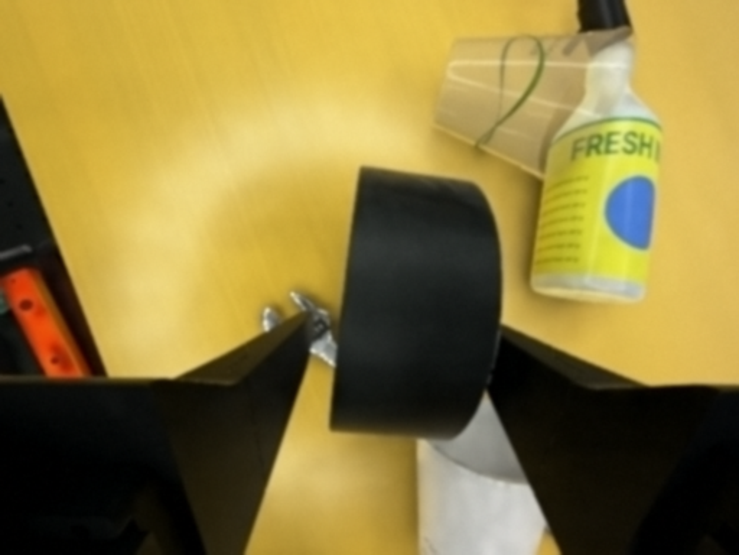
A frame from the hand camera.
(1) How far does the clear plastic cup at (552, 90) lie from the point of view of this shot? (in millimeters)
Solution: Around 160 millimeters
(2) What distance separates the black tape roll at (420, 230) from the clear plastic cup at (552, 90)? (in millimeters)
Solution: Around 150 millimeters
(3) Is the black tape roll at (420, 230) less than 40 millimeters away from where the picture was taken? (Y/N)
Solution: N
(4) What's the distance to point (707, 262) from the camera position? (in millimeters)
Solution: Around 259 millimeters
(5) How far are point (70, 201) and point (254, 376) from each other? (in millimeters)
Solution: Around 220 millimeters
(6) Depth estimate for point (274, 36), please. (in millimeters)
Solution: Around 207 millimeters
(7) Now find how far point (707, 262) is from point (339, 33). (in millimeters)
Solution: Around 390 millimeters
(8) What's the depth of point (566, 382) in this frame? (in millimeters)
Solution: Around 62 millimeters
